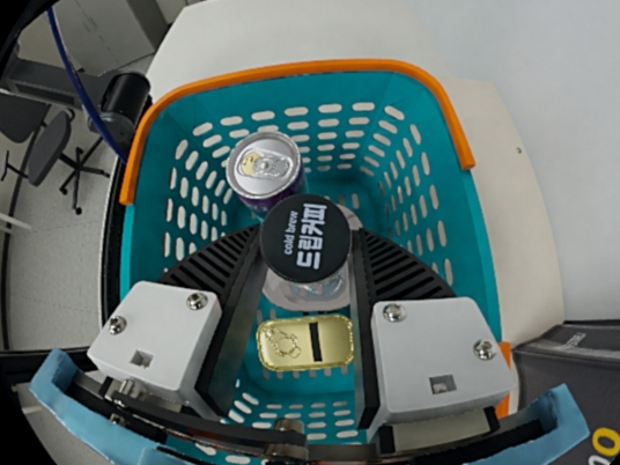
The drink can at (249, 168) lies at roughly 18 centimetres from the camera.
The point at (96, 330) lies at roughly 116 centimetres from the camera.
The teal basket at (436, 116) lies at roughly 17 centimetres from the camera.
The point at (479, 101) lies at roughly 35 centimetres from the camera.
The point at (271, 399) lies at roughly 26 centimetres from the camera.
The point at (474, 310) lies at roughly 6 centimetres from the camera.
